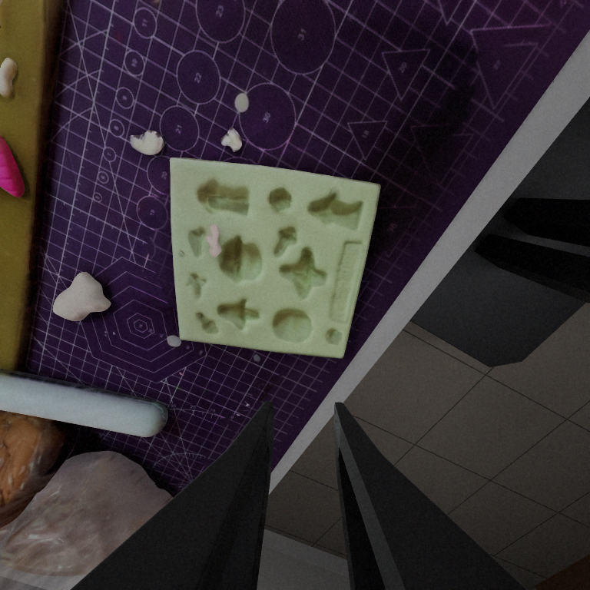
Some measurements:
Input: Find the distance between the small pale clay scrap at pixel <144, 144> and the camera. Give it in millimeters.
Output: About 146 mm.
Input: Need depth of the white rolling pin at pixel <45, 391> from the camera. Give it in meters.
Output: About 0.194 m.
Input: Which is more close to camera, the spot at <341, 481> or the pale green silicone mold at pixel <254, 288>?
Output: The spot at <341, 481>.
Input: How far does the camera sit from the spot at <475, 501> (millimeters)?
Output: About 1352 mm.
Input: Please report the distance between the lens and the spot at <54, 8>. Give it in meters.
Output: About 0.127 m.
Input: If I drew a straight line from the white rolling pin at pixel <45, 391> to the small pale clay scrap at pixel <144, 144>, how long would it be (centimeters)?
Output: About 18.7 cm.
